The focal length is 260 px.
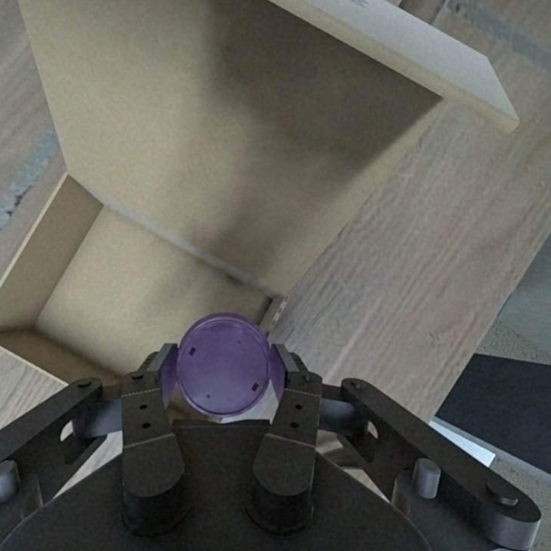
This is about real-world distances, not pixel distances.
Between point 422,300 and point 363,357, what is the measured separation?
0.272 ft

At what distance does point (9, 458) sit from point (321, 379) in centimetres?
10.1

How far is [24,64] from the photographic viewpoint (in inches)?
10.06

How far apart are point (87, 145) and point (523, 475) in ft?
5.981

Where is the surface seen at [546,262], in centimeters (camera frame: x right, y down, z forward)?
(75.1, -1.6, 90.6)

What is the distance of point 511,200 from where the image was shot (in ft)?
1.074

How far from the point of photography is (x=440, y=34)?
0.319 ft

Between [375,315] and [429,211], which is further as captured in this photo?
[429,211]

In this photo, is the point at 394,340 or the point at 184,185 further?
the point at 394,340

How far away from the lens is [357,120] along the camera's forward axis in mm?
122

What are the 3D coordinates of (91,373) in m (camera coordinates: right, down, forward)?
(-0.166, 0.089, 0.200)

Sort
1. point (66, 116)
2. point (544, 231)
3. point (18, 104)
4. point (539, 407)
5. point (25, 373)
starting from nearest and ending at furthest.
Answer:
1. point (66, 116)
2. point (25, 373)
3. point (18, 104)
4. point (544, 231)
5. point (539, 407)

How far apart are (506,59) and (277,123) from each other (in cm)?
35.5

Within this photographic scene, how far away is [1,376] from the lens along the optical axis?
20.3 centimetres

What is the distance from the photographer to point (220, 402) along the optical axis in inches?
4.74

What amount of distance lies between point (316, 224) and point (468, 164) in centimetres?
25.1

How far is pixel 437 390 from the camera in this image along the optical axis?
0.922ft

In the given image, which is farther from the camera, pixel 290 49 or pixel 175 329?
pixel 175 329

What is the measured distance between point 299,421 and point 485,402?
1.752 ft

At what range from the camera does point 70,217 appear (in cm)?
20.8

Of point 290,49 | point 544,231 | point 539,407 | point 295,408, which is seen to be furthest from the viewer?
point 539,407

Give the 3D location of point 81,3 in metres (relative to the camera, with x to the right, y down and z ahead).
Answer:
(-0.087, -0.118, 0.119)

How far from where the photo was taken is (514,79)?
1.145ft
